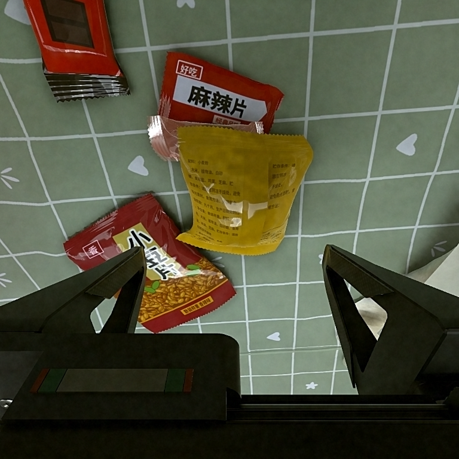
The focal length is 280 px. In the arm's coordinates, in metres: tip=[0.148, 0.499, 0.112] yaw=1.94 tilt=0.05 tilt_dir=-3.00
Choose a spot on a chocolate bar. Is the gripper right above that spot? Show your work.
Chocolate bar: pixel (62, 48)
Spot straight below the gripper: (233, 223)
Gap right in the picture ~ -0.096 m
Gap up in the picture ~ 0.100 m
Picture right, in the arm's axes = (cos(yaw), sin(yaw)) = (cos(1.94), sin(1.94)) = (-0.361, 0.933)
Picture up, in the arm's axes = (-sin(yaw), cos(yaw)) = (-0.933, -0.361)
Move = gap right * picture right + gap up * picture up = -0.096 * (-0.361, 0.933) + 0.100 * (-0.933, -0.361) = (-0.059, -0.126) m
Target = tip + move = (0.148, 0.499) + (-0.059, -0.126) = (0.089, 0.373) m
Distance to move = sqrt((-0.059)**2 + (-0.126)**2) = 0.139 m
Lined up (within 0.02 m)? 0.139 >= 0.02, so no
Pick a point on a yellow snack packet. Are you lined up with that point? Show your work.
Yellow snack packet: pixel (247, 210)
Spot straight below the gripper: (233, 223)
Gap right in the picture ~ 0.008 m
Gap up in the picture ~ 0.011 m
Picture right, in the arm's axes = (cos(yaw), sin(yaw)) = (cos(1.94), sin(1.94)) = (-0.361, 0.933)
Picture up, in the arm's axes = (-sin(yaw), cos(yaw)) = (-0.933, -0.361)
Move = gap right * picture right + gap up * picture up = 0.008 * (-0.361, 0.933) + 0.011 * (-0.933, -0.361) = (-0.013, 0.003) m
Target = tip + move = (0.148, 0.499) + (-0.013, 0.003) = (0.135, 0.502) m
Distance to move = sqrt((-0.013)**2 + 0.003**2) = 0.013 m
Lined up (within 0.02 m)? 0.013 < 0.02, so yes
